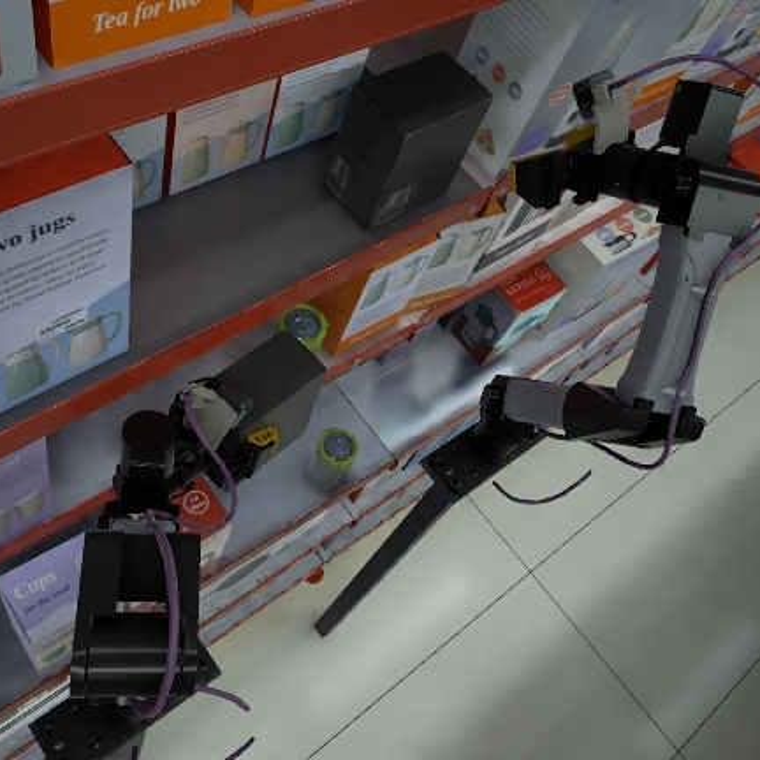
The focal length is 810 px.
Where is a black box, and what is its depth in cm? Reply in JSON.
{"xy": [393, 143], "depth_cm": 88.9}
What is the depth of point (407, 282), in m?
1.21
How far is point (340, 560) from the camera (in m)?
2.27
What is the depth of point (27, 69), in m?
0.50
